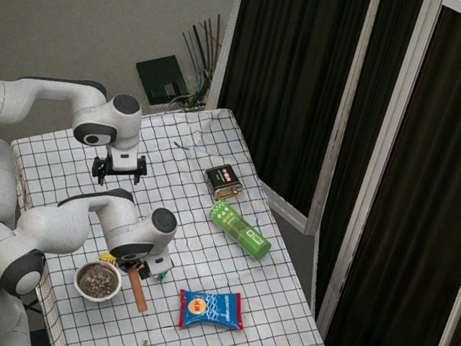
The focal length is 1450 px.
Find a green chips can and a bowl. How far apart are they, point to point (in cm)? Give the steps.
Green chips can: pixel (238, 231), depth ≈ 423.0 cm
Bowl: pixel (101, 269), depth ≈ 412.5 cm
Gap across the image ≈ 40.3 cm
Depth gap = 423.0 − 412.5 = 10.5 cm
Total distance = √(gap across the image² + depth gap²) = √(40.3² + 10.5²) = 41.6 cm
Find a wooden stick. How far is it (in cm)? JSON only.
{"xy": [137, 298], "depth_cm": 391.0}
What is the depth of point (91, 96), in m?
3.740
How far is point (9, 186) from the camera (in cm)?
381.9
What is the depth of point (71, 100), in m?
3.761
